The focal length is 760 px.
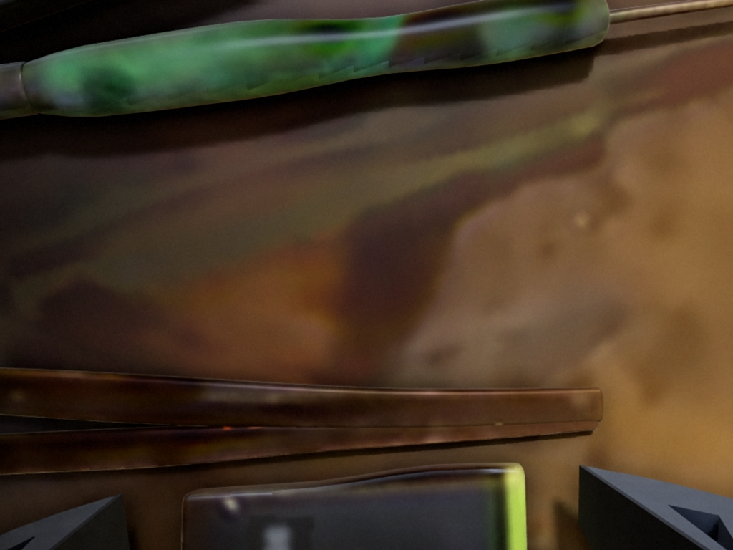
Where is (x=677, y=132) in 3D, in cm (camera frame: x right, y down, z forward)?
(5.2, -2.4, 12.7)

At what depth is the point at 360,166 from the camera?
4.93 inches

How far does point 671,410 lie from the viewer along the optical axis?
12.9 cm

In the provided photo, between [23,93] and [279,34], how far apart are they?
0.039 metres

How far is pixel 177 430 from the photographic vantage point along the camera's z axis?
0.403 ft

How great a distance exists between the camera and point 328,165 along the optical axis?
0.410ft

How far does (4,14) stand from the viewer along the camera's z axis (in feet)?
0.369

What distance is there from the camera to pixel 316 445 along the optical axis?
124 millimetres

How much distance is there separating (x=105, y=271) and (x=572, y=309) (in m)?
0.078

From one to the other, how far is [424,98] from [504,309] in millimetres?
38

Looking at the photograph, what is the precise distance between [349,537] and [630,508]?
0.147 feet

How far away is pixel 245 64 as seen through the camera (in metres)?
0.112

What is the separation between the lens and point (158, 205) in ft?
0.408

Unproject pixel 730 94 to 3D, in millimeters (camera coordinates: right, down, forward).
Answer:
(61, -30, 127)
